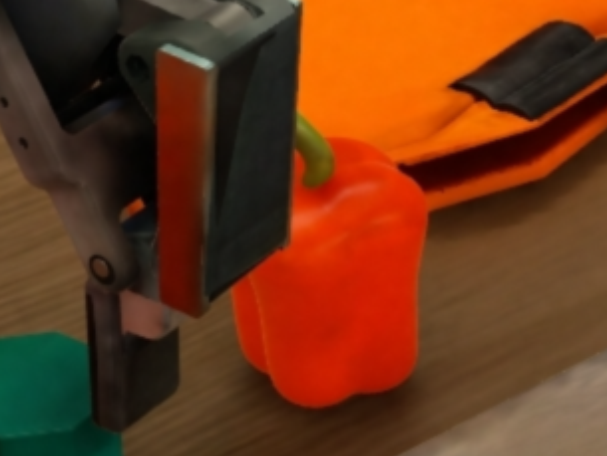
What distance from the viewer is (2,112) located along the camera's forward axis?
1.883 ft

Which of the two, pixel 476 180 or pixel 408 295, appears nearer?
pixel 408 295

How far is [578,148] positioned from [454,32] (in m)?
0.05

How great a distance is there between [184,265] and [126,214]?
20.2 cm

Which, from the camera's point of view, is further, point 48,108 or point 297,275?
point 297,275

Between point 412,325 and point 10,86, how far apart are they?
15.2cm

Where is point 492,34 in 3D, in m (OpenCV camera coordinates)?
(0.052, -0.053, 0.804)

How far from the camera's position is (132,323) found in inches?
23.36

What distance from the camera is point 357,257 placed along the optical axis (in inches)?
26.01

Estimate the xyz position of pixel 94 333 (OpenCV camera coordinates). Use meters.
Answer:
(-0.042, 0.021, 0.598)

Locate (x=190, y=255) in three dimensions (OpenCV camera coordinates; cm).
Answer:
(-2.2, 0.5, 56.4)

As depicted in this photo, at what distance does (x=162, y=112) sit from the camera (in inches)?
21.59

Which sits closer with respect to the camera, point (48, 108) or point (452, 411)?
point (48, 108)

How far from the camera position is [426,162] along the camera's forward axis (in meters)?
0.77

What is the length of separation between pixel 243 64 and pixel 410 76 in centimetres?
23.9

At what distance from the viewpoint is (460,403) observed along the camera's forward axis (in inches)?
27.27

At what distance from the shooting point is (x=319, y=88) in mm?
781

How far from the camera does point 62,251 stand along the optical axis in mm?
752

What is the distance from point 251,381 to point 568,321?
8.0 cm

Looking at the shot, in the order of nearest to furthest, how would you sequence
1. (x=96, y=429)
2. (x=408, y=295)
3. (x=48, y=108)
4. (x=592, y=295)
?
1. (x=48, y=108)
2. (x=96, y=429)
3. (x=408, y=295)
4. (x=592, y=295)

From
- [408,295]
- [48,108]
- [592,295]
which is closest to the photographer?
[48,108]

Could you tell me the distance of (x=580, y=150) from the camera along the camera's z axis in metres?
0.79

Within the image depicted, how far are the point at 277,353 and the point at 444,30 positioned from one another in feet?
0.52
